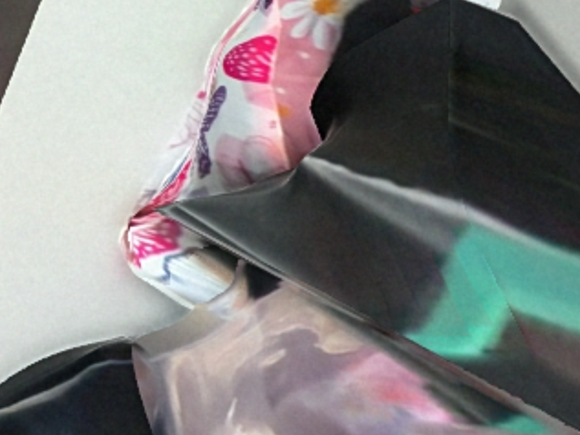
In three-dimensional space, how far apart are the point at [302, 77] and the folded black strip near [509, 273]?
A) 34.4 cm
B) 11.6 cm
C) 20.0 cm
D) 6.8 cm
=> B) 11.6 cm
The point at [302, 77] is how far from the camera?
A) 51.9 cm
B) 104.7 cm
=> A) 51.9 cm
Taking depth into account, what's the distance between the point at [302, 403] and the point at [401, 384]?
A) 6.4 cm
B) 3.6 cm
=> B) 3.6 cm
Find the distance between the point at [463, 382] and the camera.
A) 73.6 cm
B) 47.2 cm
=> B) 47.2 cm
